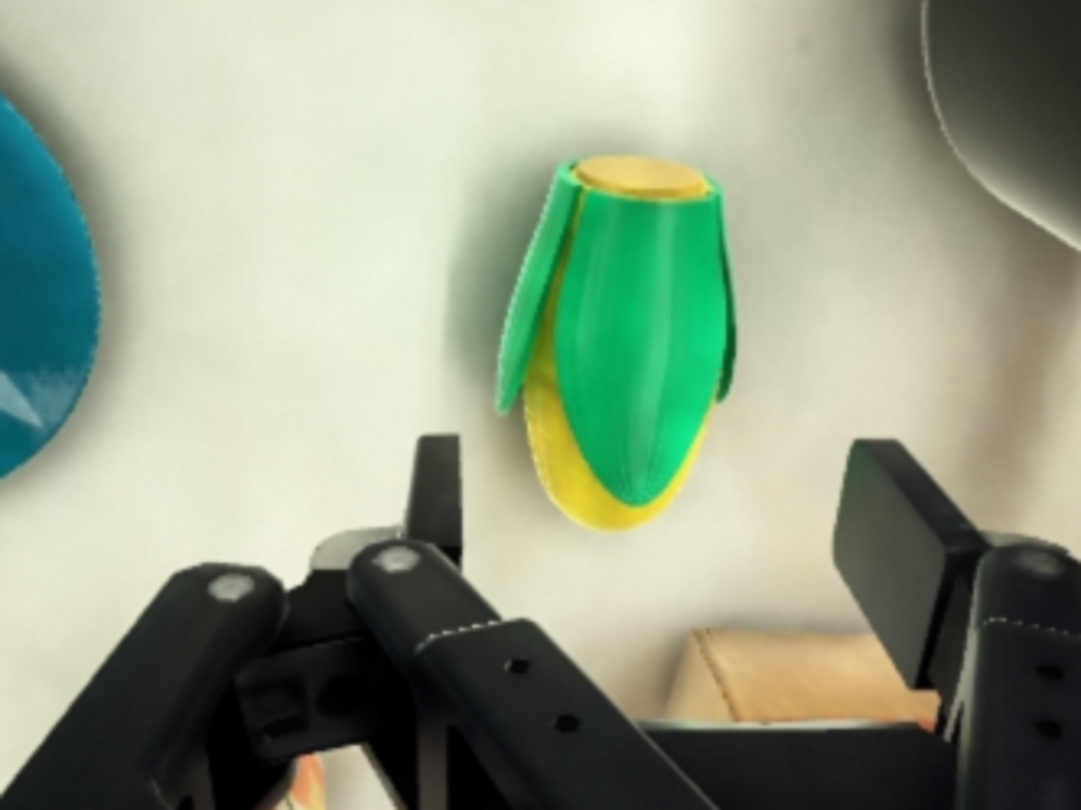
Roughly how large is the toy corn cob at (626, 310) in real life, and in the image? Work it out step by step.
True size ≈ 7.3 cm
Edge pixels: (583, 526), (657, 159)
Size in pixels = sqrt((657 - 583)^2 + (526 - 159)^2) = 374 px
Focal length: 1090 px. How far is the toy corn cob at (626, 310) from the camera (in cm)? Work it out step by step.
Depth = focal length * true size / size in pixels = 1090 * 7.3 / 374 = 21.3 cm
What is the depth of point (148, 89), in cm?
20.6
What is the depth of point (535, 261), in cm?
20.6
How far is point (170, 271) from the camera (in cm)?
22.3
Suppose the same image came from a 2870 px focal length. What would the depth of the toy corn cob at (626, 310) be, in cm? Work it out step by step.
Depth = focal length * true size / size in pixels = 2870 * 7.3 / 374 = 56.0 cm
